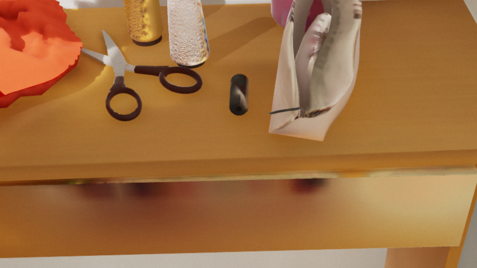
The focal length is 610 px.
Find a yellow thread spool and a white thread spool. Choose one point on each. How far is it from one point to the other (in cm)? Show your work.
Yellow thread spool: at (148, 30), depth: about 68.3 cm
White thread spool: at (185, 36), depth: about 63.0 cm
Difference in the image plane: about 5.3 cm
Depth difference = 68.3 - 63.0 = 5.3 cm
Straight-line distance = sqrt(difference in the image plane^2 + depth difference^2) = sqrt(5.3^2 + 5.3^2) = 7.5 cm
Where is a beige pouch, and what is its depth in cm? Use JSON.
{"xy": [345, 37], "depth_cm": 54.3}
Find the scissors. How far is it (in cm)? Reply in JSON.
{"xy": [119, 85], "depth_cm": 62.5}
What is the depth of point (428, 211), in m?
0.599
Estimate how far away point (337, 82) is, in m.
0.522
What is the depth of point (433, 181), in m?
0.573
